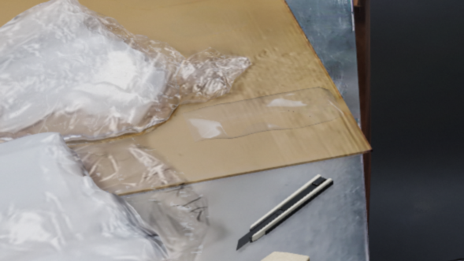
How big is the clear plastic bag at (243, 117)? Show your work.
Real span ≈ 17.5 cm
Endpoints: (187, 127), (337, 102)
Apparent span = √((337 − 187)² + (127 − 102)²) = 152 px
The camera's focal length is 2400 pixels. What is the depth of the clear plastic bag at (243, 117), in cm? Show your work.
Distance from the camera = focal length × real span / apparent span = 2400 × 17.5 / 152 = 276.3 cm
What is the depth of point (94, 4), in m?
3.023
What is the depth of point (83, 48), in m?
2.805
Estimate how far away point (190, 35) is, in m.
2.941
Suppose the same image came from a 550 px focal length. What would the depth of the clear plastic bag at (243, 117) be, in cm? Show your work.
Distance from the camera = focal length × real span / apparent span = 550 × 17.5 / 152 = 63.3 cm
